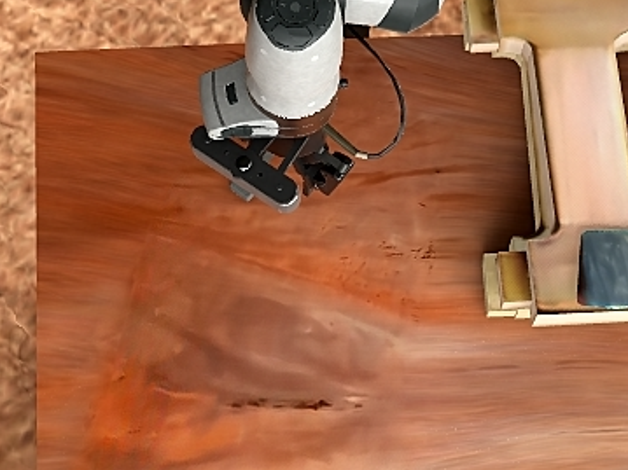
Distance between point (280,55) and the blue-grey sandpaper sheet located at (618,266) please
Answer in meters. Roughly 0.48 meters
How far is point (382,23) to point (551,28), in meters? Roughly 0.37 meters
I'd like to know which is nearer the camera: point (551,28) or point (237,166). Point (237,166)
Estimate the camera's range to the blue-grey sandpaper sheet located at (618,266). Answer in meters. Roughly 1.59 meters
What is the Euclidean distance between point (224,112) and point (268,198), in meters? Roughly 0.09 meters
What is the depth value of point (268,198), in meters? Roughly 1.45 meters
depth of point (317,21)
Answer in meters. Roughly 1.30 meters
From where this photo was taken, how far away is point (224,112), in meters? Roughly 1.43 meters
